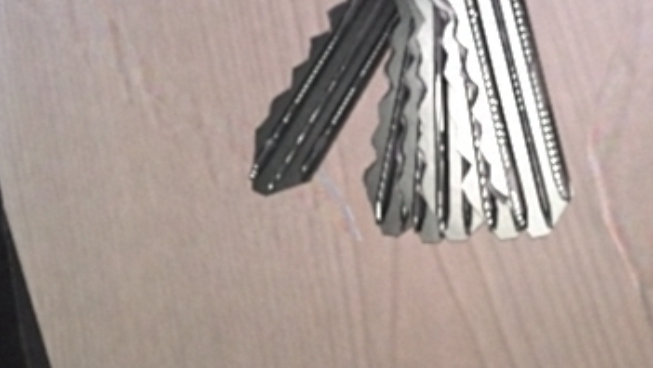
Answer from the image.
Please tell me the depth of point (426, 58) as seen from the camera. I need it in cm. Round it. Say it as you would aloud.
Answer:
Fifteen centimetres.
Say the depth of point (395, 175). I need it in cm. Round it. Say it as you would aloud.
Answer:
Fifteen centimetres.
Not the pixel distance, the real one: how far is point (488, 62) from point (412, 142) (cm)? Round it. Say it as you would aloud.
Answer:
One centimetre.
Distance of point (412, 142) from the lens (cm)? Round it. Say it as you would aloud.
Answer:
Fifteen centimetres.
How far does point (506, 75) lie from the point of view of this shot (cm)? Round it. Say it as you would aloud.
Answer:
Fourteen centimetres.
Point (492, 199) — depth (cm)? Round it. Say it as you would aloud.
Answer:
Fourteen centimetres.
